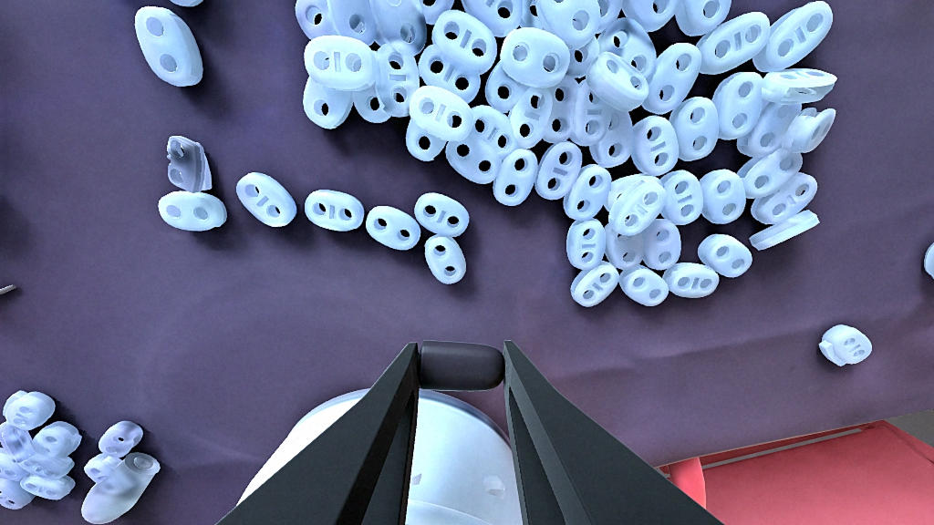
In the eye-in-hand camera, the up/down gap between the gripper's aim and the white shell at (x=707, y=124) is 2.7 inches up.
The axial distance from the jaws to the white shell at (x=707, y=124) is 1.7 inches.
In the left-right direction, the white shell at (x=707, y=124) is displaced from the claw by 3.6 inches right.
